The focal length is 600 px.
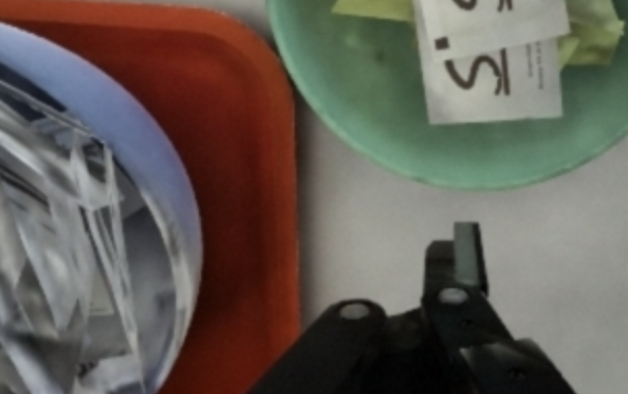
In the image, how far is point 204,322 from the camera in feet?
0.926

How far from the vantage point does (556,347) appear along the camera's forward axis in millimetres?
259

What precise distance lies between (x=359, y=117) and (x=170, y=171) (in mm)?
60

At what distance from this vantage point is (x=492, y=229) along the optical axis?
242 millimetres

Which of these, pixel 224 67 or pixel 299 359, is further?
pixel 224 67

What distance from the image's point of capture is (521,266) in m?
0.246

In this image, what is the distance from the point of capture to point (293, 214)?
0.239m

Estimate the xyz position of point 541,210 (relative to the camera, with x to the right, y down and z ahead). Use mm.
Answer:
(94, 6, 234)

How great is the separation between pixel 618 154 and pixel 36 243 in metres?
0.200

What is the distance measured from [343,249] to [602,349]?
0.127 metres

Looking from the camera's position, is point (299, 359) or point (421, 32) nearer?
point (299, 359)

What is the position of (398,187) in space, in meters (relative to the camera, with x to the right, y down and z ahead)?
(0.036, -0.004, 0.242)

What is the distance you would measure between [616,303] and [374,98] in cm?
14.5

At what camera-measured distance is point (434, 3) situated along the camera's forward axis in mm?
170

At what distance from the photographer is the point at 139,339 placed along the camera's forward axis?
0.811ft

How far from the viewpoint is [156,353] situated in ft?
0.755
